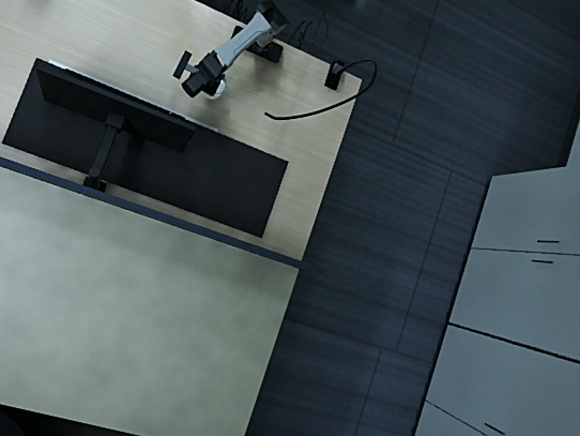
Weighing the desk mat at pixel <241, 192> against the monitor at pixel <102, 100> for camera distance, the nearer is the monitor.
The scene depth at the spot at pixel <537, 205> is 2.83 m.
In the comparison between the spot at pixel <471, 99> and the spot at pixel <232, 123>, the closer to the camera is the spot at pixel <232, 123>.
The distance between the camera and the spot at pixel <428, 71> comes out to 3.22 m.
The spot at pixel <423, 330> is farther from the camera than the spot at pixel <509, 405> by 0.66 m.
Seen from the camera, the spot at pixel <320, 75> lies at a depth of 2.24 m.
